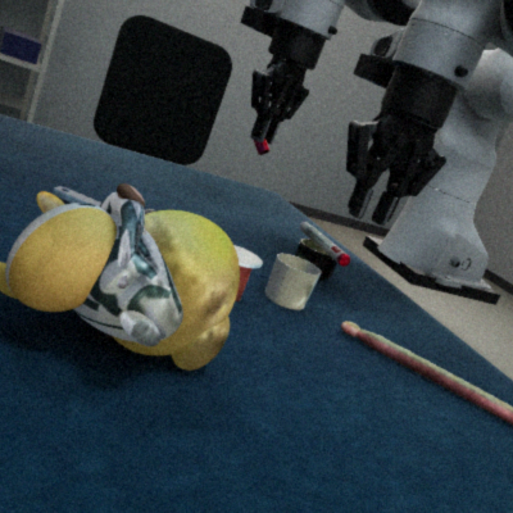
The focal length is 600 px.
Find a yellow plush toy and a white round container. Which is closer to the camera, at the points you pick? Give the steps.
Yellow plush toy: at (175, 307), depth: about 40.7 cm
White round container: at (289, 271), depth: about 65.5 cm
Comparison: 40.7 < 65.5
Answer: yellow plush toy
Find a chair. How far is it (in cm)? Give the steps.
Pixel: (176, 96)
Edge pixels: (106, 73), (219, 106)
Apparent size = sqrt((219 - 106)^2 + (106 - 73)^2) = 118 px
True size: about 42.4 cm
Depth = focal length * true size / apparent size = 600 * 42.4 / 118 = 215.6 cm
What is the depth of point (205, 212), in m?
0.928
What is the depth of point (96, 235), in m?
0.397
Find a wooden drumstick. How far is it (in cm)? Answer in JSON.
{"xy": [512, 413], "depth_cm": 59.4}
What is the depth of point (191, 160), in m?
2.354
